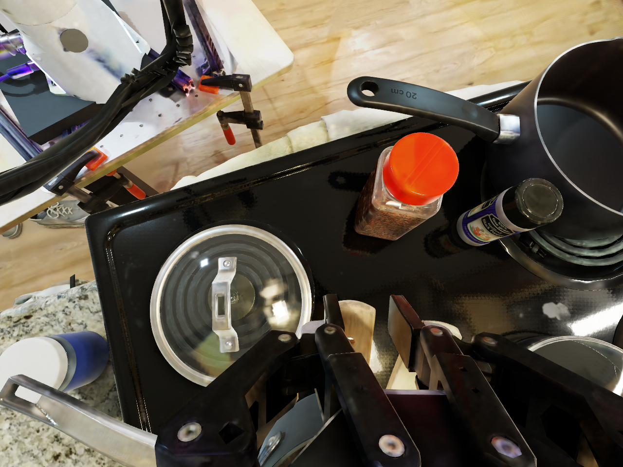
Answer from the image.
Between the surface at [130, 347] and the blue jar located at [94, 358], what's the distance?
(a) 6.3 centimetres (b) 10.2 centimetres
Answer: a
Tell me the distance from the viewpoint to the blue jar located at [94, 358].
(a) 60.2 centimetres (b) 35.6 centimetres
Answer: b
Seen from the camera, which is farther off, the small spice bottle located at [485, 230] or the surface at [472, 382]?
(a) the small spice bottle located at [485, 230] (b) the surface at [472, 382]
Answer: a
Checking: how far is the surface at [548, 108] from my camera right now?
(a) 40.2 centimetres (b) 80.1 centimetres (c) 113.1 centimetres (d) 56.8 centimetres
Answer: a
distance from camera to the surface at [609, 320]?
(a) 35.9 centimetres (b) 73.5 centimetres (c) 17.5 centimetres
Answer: a
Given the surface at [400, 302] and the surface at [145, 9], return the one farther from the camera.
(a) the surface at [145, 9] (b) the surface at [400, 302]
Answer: a
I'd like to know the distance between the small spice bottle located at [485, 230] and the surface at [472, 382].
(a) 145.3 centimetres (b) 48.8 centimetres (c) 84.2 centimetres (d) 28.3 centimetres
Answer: d
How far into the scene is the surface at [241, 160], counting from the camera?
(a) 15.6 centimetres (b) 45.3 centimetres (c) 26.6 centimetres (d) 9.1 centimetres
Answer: b
